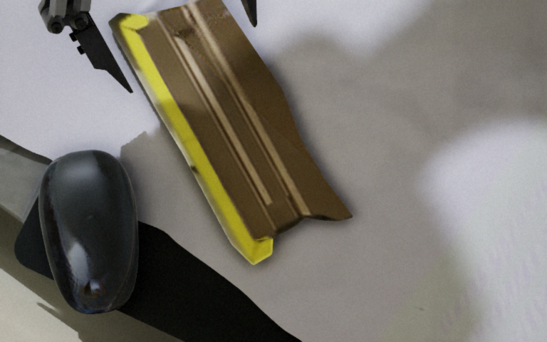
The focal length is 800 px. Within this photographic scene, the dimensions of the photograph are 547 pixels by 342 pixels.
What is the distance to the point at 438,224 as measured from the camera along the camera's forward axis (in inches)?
20.39

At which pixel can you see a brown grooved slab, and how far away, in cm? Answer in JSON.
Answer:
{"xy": [201, 66], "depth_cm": 52.0}

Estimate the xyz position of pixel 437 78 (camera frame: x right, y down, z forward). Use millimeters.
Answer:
(110, -62, 535)

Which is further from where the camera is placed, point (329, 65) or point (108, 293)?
point (329, 65)

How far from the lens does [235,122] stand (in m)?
0.52

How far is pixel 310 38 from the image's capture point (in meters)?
0.53

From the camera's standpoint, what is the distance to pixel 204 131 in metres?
0.52

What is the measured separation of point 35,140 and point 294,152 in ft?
0.55

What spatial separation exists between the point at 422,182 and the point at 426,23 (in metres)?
0.11

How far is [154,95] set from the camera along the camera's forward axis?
1.688 feet

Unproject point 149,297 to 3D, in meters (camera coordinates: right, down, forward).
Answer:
(-0.079, 0.081, 0.510)

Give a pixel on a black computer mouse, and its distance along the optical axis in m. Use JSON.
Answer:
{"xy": [97, 273], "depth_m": 0.489}

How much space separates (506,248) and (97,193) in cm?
26.0

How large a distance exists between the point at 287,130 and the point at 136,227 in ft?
0.38

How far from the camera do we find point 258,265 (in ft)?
1.69

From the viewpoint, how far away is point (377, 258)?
1.696 feet

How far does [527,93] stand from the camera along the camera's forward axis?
0.53m
